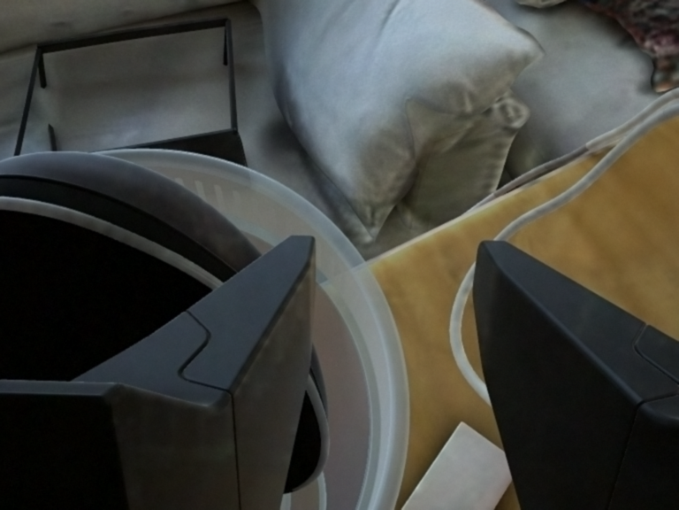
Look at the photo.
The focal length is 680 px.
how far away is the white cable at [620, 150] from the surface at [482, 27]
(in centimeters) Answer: 66.1
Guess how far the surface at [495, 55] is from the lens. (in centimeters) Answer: 82.1
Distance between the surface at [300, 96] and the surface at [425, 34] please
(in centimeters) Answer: 22.6
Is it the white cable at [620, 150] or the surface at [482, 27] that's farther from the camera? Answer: surface at [482, 27]
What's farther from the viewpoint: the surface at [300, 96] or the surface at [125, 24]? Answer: surface at [125, 24]
